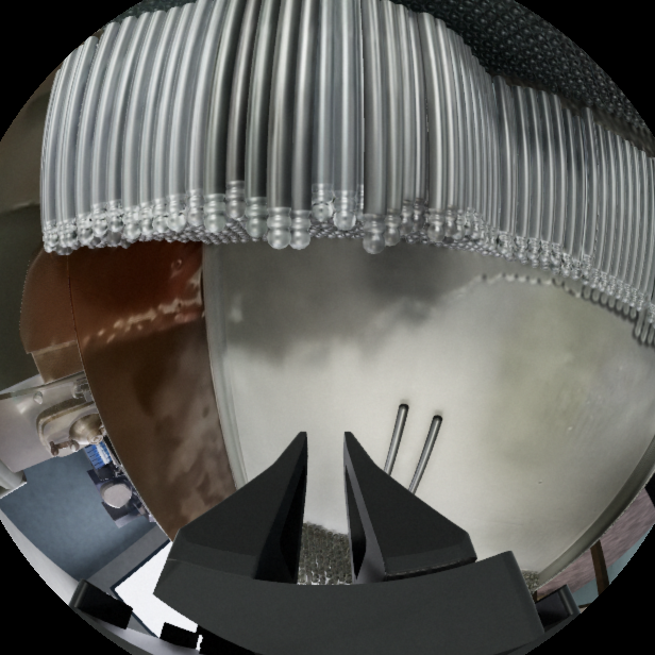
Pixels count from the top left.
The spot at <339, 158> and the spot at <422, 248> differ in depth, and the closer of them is the spot at <339, 158>.
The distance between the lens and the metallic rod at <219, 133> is 0.08m.
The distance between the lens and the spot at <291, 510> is 0.08m.
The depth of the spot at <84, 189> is 0.07m.
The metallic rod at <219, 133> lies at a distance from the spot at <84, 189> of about 0.08m.
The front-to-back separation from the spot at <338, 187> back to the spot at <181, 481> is 0.15m.
